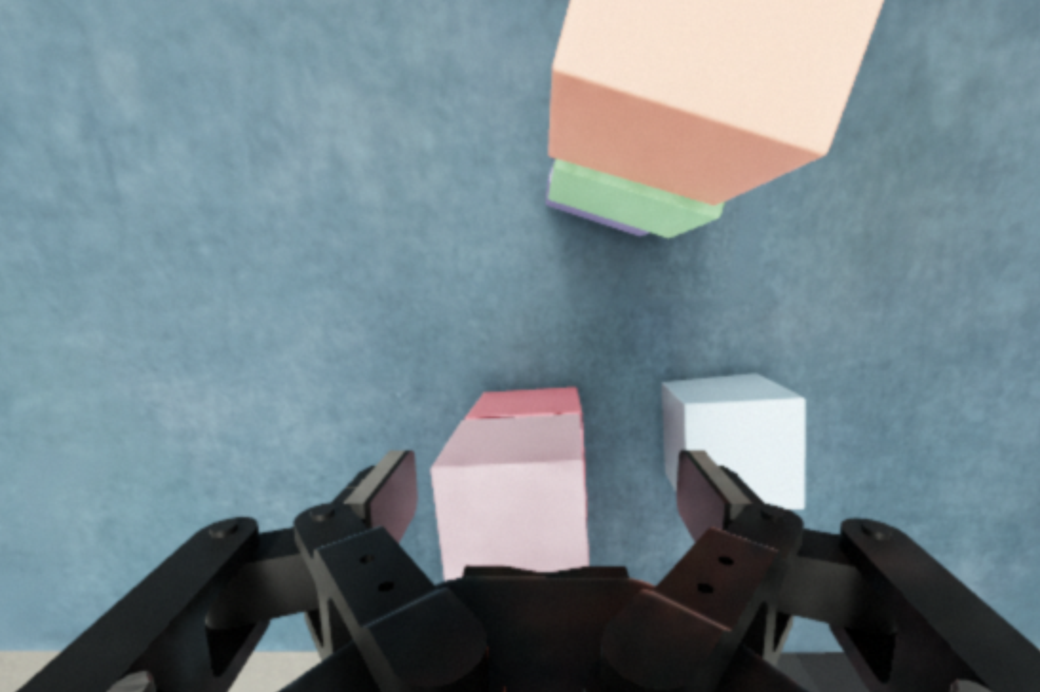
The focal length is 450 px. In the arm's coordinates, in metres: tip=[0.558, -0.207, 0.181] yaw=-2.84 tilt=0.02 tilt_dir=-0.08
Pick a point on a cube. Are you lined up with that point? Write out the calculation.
Cube: at (512, 400)
Where the gripper would land: (550, 365)
Gap right in the image ~ -0.026 m
Gap up in the image ~ -0.018 m
Image right, in the arm's axes = (cos(yaw), sin(yaw)) = (cos(-2.84), sin(-2.84)) = (-0.955, -0.297)
Image up, in the arm's axes = (-sin(yaw), cos(yaw)) = (0.297, -0.955)
Move = gap right * image right + gap up * image up = -0.026 * (-0.955, -0.297) + (-0.018) * (0.297, -0.955) = (0.019, 0.025) m
Target = tip + move = (0.558, -0.207) + (0.019, 0.025) = (0.577, -0.182) m
Distance to move = sqrt(0.019**2 + 0.025**2) = 0.031 m
Lined up (within 0.02 m)? 0.031 >= 0.02, so no
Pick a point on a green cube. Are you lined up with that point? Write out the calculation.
Green cube: at (575, 183)
Where the gripper would land: (550, 365)
Gap right in the image ~ 0.012 m
Gap up in the image ~ 0.103 m
Image right, in the arm's axes = (cos(yaw), sin(yaw)) = (cos(-2.84), sin(-2.84)) = (-0.955, -0.297)
Image up, in the arm's axes = (-sin(yaw), cos(yaw)) = (0.297, -0.955)
Move = gap right * image right + gap up * image up = 0.012 * (-0.955, -0.297) + 0.103 * (0.297, -0.955) = (0.019, -0.102) m
Target = tip + move = (0.558, -0.207) + (0.019, -0.102) = (0.577, -0.309) m
Distance to move = sqrt(0.019**2 + (-0.102)**2) = 0.104 m
Lined up (within 0.02 m)? 0.104 >= 0.02, so no
